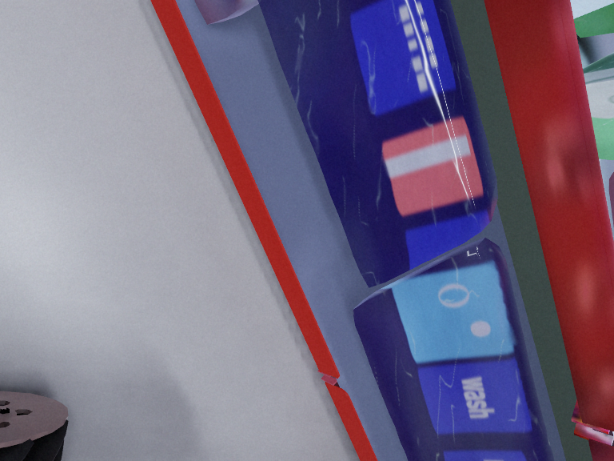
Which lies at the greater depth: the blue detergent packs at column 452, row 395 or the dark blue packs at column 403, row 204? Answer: The blue detergent packs
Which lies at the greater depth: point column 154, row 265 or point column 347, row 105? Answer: Point column 154, row 265
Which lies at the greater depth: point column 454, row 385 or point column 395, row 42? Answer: Point column 454, row 385
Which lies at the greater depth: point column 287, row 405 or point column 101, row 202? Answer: Point column 287, row 405
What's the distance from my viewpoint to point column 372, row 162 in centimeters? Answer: About 37.9 cm
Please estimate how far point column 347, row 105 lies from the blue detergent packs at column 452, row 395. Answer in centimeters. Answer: About 40.8 cm
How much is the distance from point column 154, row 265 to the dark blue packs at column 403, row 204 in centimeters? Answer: About 32.5 cm
